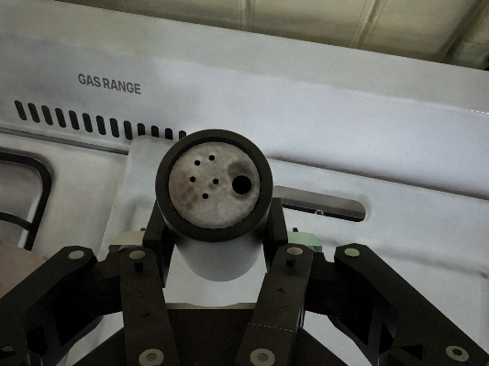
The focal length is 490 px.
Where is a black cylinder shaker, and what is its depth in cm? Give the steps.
Pixel: (211, 221)
Edges: (155, 192), (267, 215)
Span in pixels = √((267 − 155)² + (215 − 192)²) = 114 px
Physical span ≈ 3.6 cm
Depth = focal length × physical span ÷ span in pixels = 490 × 3.6 ÷ 114 = 15.5 cm
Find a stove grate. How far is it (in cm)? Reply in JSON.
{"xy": [10, 218], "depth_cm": 37.2}
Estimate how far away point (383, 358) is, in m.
0.130
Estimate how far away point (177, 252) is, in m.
0.345
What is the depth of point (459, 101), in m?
0.313
